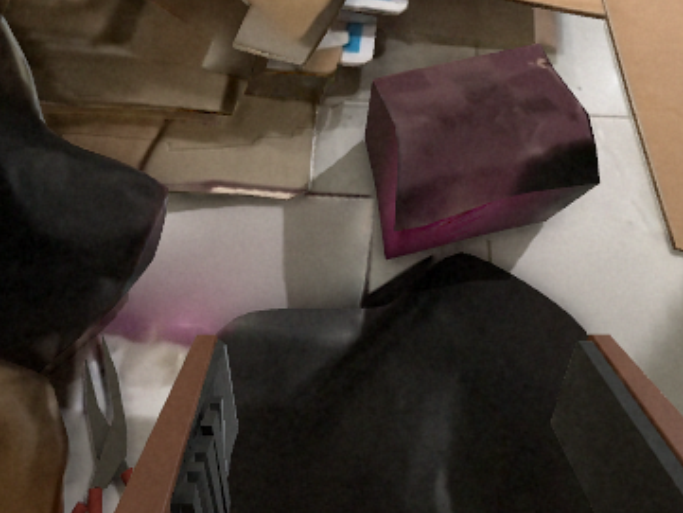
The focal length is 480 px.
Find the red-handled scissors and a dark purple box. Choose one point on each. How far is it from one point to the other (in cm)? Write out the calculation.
Red-handled scissors: at (106, 440), depth ≈ 33.6 cm
Dark purple box: at (487, 163), depth ≈ 32.1 cm
Gap across the image ≈ 32.1 cm
Depth gap = 33.6 − 32.1 = 1.5 cm
Total distance = √(gap across the image² + depth gap²) = √(32.1² + 1.5²) = 32.1 cm
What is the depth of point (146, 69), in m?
0.385
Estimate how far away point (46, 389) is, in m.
0.341
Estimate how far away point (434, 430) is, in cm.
31.9
